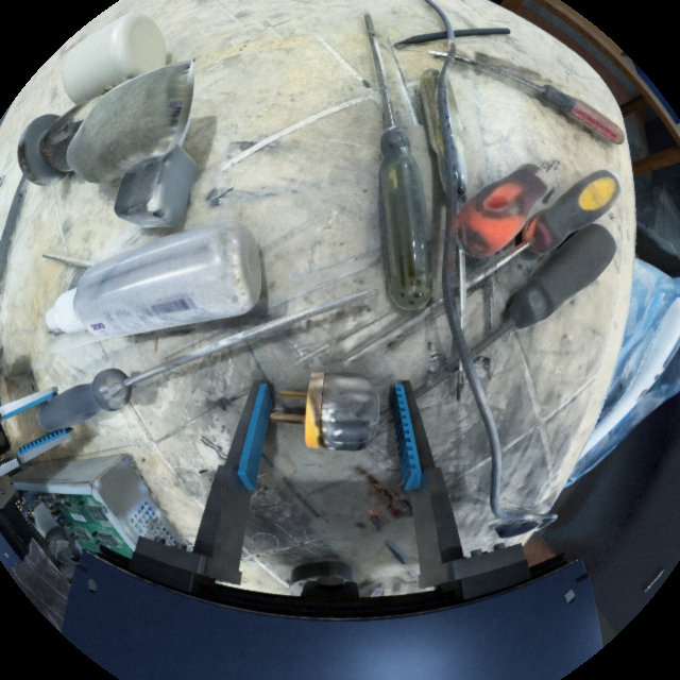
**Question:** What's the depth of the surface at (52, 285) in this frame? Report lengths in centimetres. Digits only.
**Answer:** 13.2

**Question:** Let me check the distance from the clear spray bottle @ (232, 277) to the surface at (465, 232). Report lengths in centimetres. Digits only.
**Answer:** 10.0

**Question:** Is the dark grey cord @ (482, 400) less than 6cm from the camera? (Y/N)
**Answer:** N

